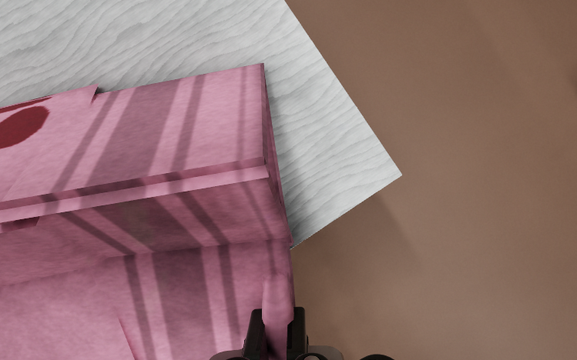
Depth to the surface at (293,225), please.
around 15.9 cm
Distance of the surface at (330,151) from the lens?
around 15.6 cm
Tell me the distance from the camera to the surface at (417,95).
around 22.4 cm
For this image, determine the depth of the surface at (182,270).
around 14.7 cm
How much distance lies between the surface at (152,289) and the surface at (330,151), point to point?
around 9.5 cm
